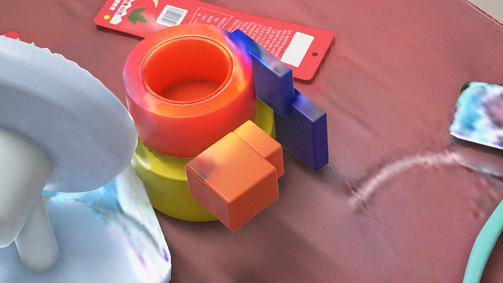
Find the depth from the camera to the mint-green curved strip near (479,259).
102.7 centimetres

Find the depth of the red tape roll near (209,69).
110.7 centimetres

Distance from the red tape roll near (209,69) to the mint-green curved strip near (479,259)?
28.5 centimetres

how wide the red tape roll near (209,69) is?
12.6 centimetres

